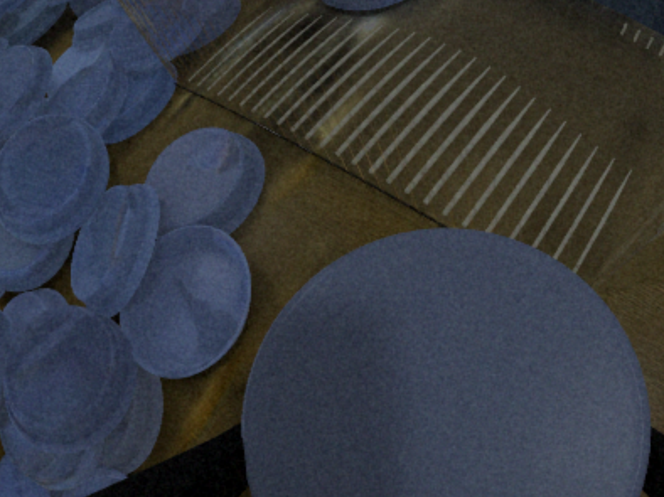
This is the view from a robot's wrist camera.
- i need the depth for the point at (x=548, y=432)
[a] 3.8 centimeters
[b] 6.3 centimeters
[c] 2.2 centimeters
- [b] 6.3 centimeters
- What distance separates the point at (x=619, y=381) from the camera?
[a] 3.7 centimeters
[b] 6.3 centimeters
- [b] 6.3 centimeters
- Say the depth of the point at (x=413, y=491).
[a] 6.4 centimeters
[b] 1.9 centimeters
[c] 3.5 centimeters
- [a] 6.4 centimeters
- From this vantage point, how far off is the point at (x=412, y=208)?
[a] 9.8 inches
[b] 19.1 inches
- [a] 9.8 inches
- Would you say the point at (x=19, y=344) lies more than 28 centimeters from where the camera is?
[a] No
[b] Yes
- [a] No
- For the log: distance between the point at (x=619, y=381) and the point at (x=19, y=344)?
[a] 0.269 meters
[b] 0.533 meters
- [a] 0.269 meters
